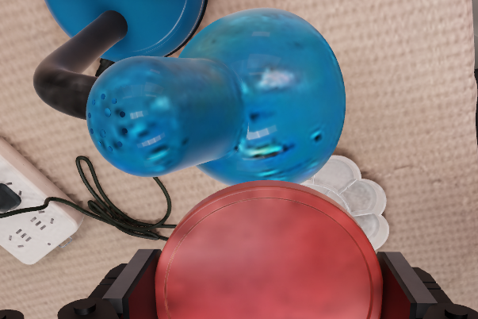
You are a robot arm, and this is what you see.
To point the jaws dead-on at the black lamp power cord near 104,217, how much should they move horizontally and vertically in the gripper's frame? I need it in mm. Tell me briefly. It's 181 mm left and 88 mm down.
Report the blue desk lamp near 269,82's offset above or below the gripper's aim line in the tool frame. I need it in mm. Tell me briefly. That's 61 mm up, gripper frame.
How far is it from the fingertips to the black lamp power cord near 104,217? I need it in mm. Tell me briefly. approx 392 mm
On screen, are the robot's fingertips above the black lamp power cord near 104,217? No.
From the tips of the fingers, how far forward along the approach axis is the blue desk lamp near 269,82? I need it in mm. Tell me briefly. 101 mm forward.
